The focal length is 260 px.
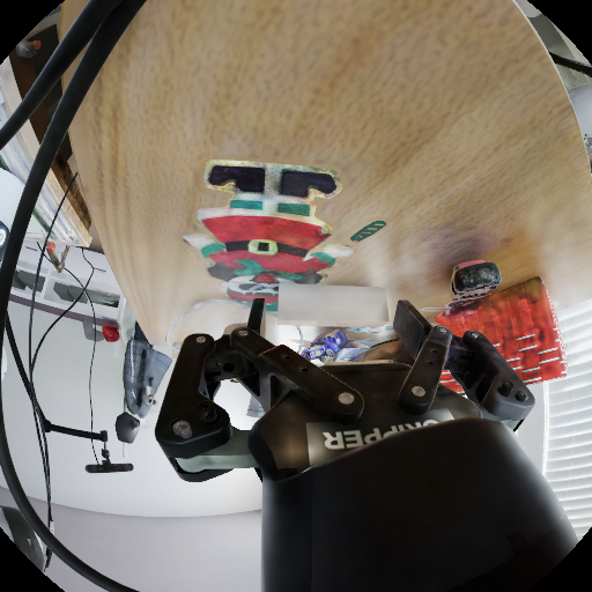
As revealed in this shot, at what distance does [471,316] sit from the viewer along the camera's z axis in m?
0.196

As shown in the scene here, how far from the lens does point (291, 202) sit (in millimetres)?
100

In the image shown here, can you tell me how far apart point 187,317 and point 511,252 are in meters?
0.295

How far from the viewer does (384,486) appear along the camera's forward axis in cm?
3.2

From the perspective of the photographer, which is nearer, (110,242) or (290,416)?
(290,416)

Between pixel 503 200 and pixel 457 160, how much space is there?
3.8 cm

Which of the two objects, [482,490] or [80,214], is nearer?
[482,490]

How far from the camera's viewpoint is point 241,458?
0.067 m

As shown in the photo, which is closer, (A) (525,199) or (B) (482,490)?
(B) (482,490)

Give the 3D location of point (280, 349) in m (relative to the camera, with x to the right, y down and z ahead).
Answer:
(-0.006, 0.020, 0.095)

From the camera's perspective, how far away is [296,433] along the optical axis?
68 mm

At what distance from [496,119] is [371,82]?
0.043 meters

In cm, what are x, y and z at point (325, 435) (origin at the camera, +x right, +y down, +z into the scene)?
(0.9, 4.0, 6.7)

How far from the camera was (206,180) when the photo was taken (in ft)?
0.286

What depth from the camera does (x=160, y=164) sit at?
77 mm

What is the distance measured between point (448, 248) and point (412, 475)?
0.415ft

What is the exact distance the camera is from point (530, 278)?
15.0cm
